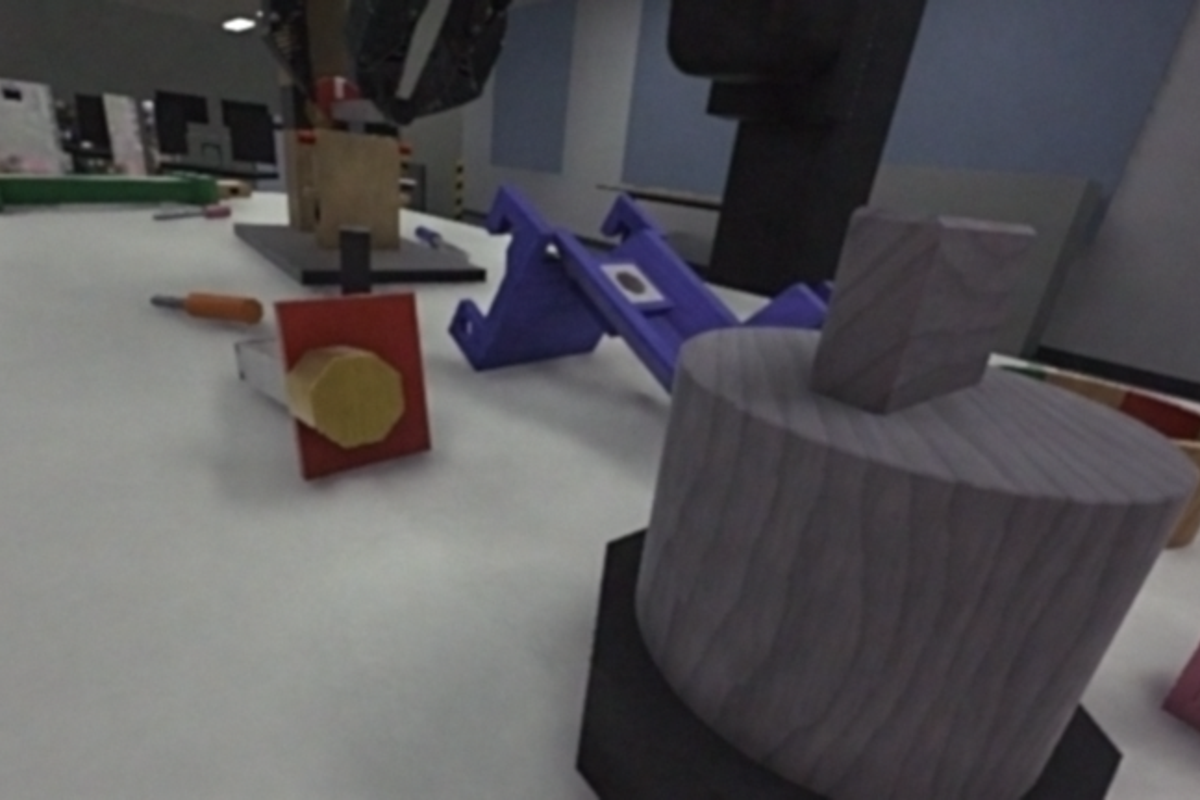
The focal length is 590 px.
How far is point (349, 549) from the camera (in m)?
0.137
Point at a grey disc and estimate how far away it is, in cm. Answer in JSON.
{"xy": [999, 534], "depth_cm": 5.4}
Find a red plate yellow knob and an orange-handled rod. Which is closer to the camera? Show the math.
Red plate yellow knob: at (347, 415), depth: about 14.2 cm
Orange-handled rod: at (243, 308), depth: about 26.9 cm
Comparison: 14.2 < 26.9
Closer to the camera: red plate yellow knob
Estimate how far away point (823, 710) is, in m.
0.065
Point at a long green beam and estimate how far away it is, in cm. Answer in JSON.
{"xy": [93, 189], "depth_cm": 59.0}
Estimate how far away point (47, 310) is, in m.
0.276
